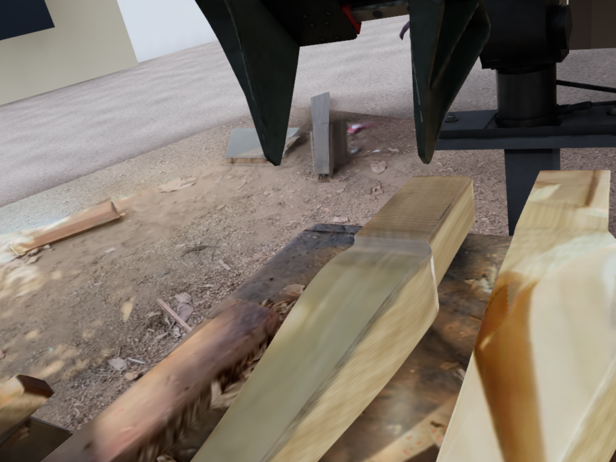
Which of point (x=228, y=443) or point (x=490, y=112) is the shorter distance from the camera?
Looks like point (x=228, y=443).
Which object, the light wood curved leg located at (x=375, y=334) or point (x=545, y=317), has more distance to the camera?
That's the light wood curved leg located at (x=375, y=334).
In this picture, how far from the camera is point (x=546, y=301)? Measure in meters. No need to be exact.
It's about 0.25 m away.
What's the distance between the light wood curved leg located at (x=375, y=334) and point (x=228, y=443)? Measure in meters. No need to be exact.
It's about 0.09 m.
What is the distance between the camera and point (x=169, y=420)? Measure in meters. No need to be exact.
Depth: 0.31 m.
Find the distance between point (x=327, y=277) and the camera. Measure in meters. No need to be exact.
0.31 m or so.
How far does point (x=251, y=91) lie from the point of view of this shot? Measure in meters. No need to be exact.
The depth is 0.29 m.
